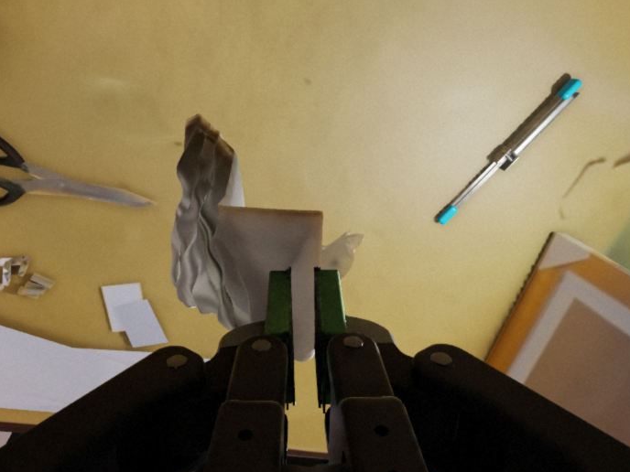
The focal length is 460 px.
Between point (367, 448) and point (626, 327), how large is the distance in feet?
1.50

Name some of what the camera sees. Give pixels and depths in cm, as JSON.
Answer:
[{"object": "scissors", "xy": [28, 186], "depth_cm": 40.2}]

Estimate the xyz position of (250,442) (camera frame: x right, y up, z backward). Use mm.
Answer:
(-11, -34, -77)

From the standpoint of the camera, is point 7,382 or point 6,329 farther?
point 7,382

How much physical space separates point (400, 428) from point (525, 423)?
25 millimetres

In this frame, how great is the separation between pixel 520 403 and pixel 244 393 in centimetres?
5.3

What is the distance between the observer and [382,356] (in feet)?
0.37

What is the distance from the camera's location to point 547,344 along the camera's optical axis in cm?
51.1

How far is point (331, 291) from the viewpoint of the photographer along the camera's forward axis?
0.14 m

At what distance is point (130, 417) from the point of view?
8.8 centimetres

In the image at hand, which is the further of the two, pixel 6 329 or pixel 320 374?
pixel 6 329

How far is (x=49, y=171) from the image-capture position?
0.40 m

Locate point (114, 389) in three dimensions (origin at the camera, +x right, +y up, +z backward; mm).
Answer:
(-41, -31, -92)

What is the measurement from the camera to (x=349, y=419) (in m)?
0.08

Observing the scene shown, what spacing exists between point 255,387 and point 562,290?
48.9 cm

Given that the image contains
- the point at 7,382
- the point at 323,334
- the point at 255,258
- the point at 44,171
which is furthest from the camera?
the point at 7,382

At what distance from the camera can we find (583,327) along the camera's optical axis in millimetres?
476

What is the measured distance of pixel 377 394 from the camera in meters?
0.09
